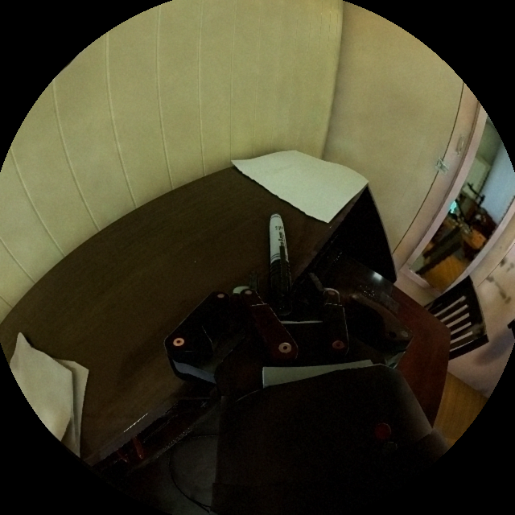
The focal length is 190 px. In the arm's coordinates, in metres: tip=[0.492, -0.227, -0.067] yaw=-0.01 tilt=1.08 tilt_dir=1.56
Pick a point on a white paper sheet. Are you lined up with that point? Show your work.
White paper sheet: pixel (324, 197)
Spot straight below the gripper: (280, 282)
Error right in the picture ≈ 0.094 m
Error up in the picture ≈ 0.182 m
Picture right, in the arm's axes = (cos(yaw), sin(yaw)) = (cos(-0.01), sin(-0.01)) = (1.000, -0.010)
Picture up, in the arm's axes = (-sin(yaw), cos(yaw)) = (0.010, 1.000)
Move = error right · picture right + error up · picture up = 0.094 · (1.000, -0.010) + 0.182 · (0.010, 1.000) = (0.096, 0.181) m
Target = tip + move = (0.492, -0.227) + (0.096, 0.181) = (0.588, -0.046) m
Length of the move = √(0.096² + 0.181²) = 0.205 m
Lined up (within 0.02 m)? 0.205 ≥ 0.02, so no
